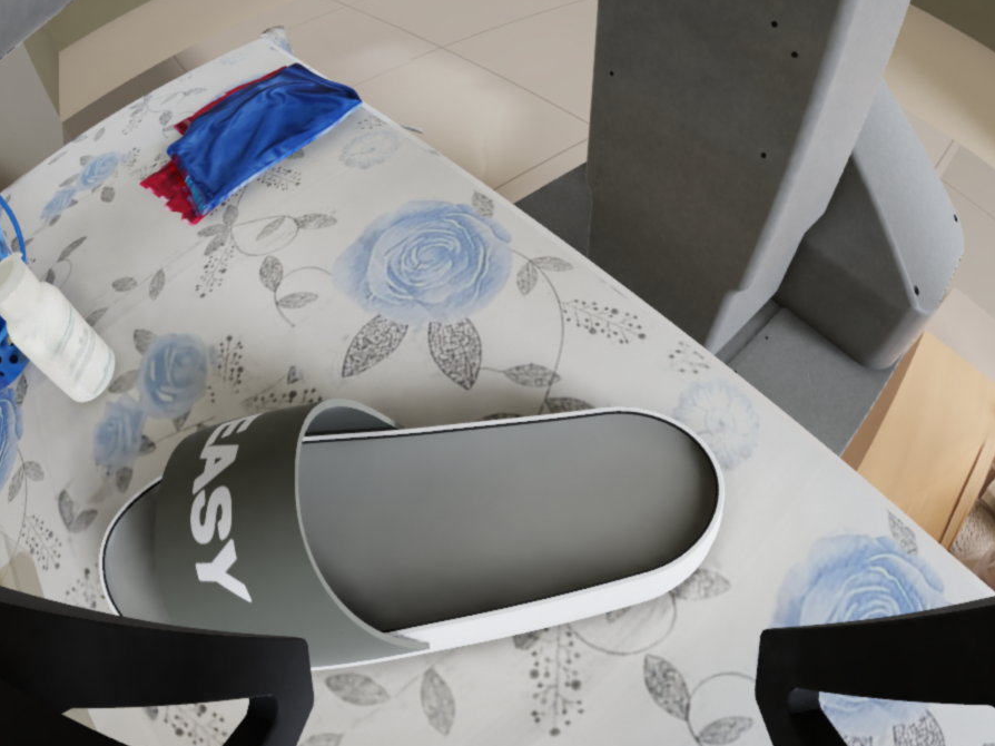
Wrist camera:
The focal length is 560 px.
Tell me how far into the scene the white bottle at (68, 362) sits, measured from the camera. [inches]
approx. 9.3 inches
What left-right shift would put the TCP in line with the white bottle at (68, 362) (inches)?
left: 10.9 inches
Before grasping the spot at pixel (767, 126), should you move the gripper right? Write 1 for yes and 0 for no.
1
quick check: the spot at pixel (285, 569) left or right of the tool tip
left
